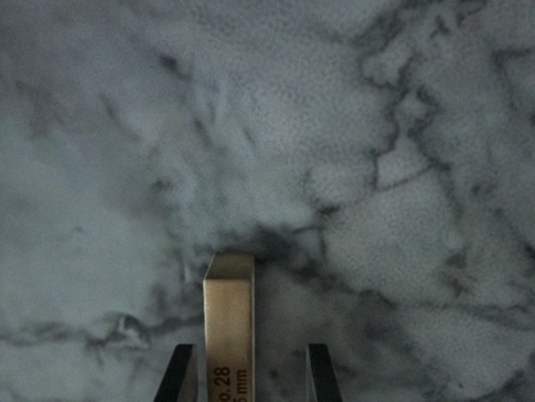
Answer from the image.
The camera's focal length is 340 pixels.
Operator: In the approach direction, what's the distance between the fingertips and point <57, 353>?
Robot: around 1.5 cm
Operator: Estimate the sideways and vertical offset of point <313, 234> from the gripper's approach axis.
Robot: right: 2.1 cm; up: 4.2 cm
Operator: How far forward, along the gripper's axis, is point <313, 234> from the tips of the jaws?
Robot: around 1.7 cm
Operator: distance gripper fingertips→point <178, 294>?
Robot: around 3.8 cm
